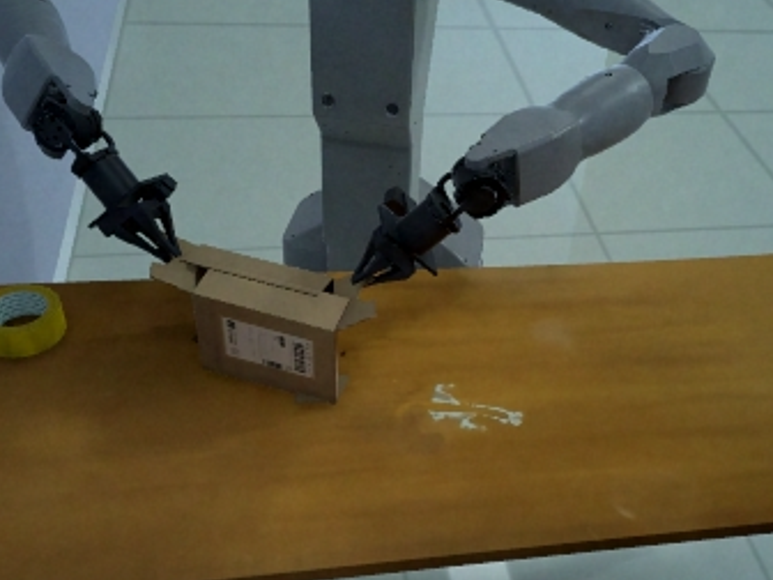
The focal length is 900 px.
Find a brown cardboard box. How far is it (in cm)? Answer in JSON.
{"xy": [242, 341], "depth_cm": 121.5}
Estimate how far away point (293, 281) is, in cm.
121.1
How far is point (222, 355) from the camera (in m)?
1.243
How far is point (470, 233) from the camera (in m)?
2.260
